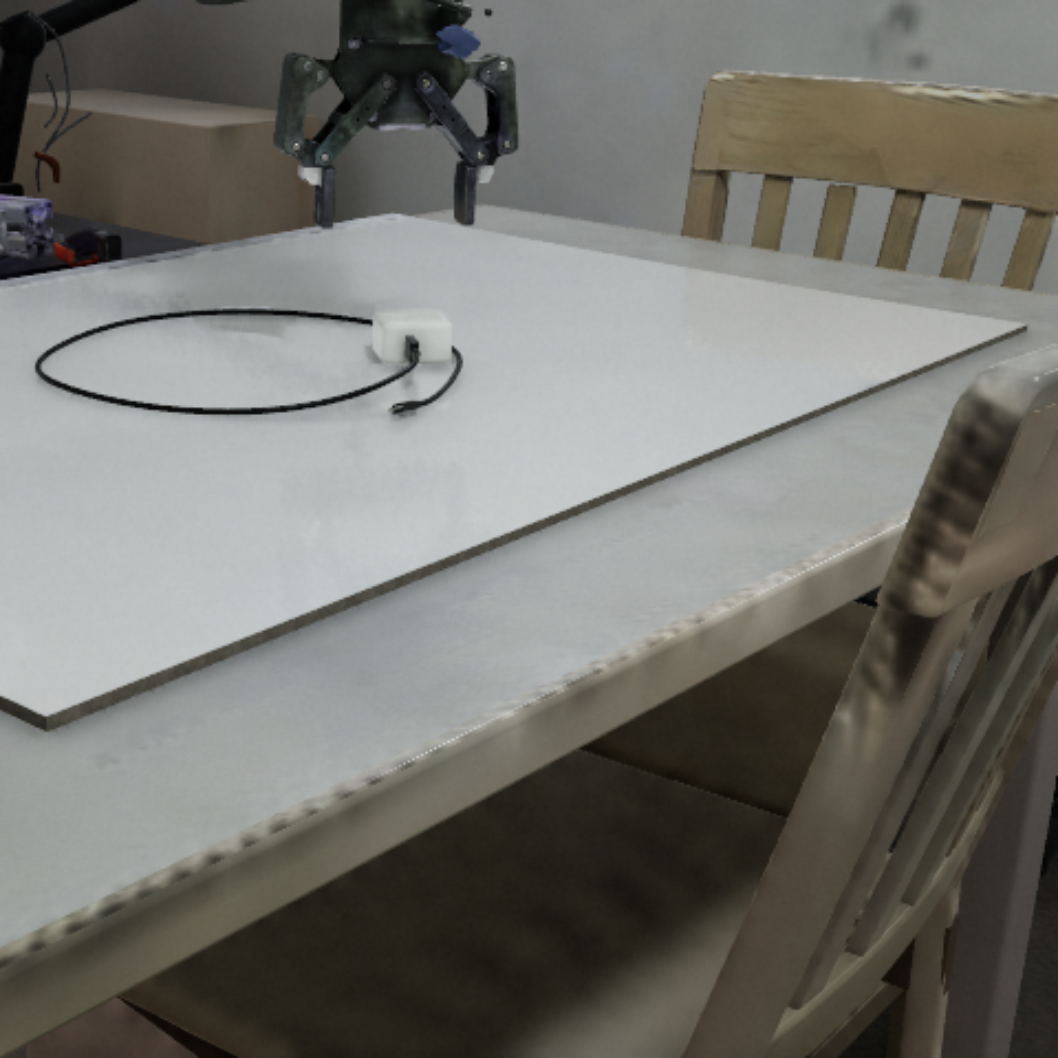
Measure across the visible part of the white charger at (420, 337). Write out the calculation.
True span ≈ 5.1 cm
Opposite edges: (373, 337), (451, 337)
Apparent span = 451 − 373 = 78 px
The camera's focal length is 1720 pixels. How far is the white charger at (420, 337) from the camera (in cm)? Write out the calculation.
Distance from the camera = focal length × true span / apparent span = 1720 × 5.1 / 78 = 112.5 cm
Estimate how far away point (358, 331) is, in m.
1.171
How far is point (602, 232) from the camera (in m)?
1.590
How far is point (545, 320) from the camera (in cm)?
121.5
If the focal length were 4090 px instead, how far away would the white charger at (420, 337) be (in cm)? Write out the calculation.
Distance from the camera = focal length × true span / apparent span = 4090 × 5.1 / 78 = 267.4 cm
